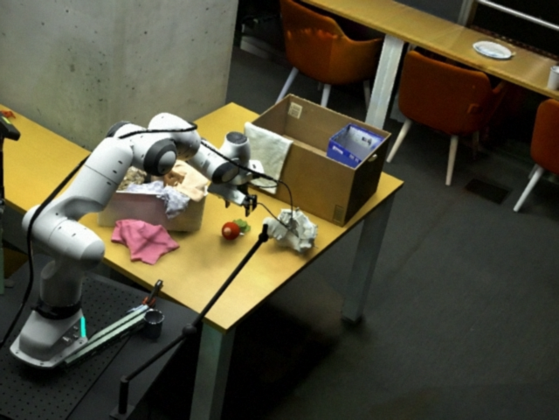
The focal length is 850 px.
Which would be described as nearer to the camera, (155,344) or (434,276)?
(155,344)

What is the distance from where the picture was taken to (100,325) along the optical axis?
2.56 meters

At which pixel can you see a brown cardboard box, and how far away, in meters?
[351,191], 3.125 meters

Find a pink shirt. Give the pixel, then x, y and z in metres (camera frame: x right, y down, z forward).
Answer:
[138,235], at (-0.478, 0.087, 2.874)

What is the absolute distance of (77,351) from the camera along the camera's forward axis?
93.94 inches

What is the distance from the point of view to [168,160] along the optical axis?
2.31 metres

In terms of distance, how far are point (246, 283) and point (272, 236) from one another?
0.22 m

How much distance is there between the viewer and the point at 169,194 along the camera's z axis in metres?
2.91

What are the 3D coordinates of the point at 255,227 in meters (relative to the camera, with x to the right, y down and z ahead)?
(-0.089, 0.066, 3.128)

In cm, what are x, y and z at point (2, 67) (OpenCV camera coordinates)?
(-114.5, -58.6, 350.7)

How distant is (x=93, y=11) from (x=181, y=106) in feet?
2.10

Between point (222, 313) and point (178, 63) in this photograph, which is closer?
point (222, 313)

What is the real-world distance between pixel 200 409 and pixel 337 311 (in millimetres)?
1199

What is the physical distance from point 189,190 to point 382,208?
0.97 m

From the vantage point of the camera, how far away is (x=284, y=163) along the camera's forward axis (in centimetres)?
321.1

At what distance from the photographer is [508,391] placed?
3683 mm

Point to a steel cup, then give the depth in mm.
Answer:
(156, 319), 2578 mm

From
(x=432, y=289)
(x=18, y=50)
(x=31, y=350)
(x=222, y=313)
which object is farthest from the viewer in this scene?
(x=432, y=289)

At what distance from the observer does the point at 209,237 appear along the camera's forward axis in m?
3.04

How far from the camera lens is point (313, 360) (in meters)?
3.66

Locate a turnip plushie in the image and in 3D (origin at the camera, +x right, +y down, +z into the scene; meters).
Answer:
[229,227], at (-0.177, 0.063, 2.999)
